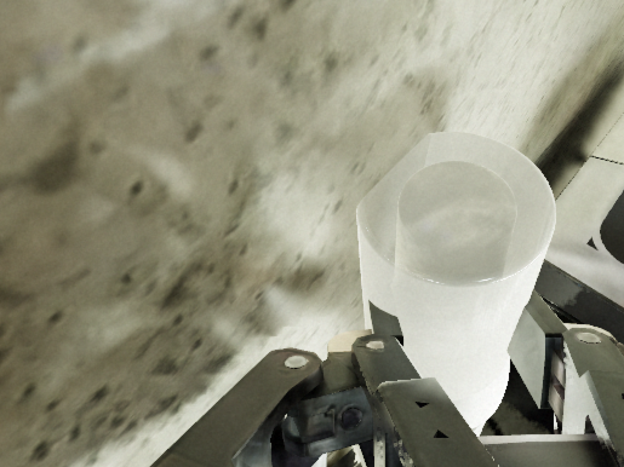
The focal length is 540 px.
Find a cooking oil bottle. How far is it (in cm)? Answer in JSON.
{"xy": [487, 253], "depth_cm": 12.5}
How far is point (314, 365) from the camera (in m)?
0.12
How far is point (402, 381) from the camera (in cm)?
10.2
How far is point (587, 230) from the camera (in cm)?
27.7
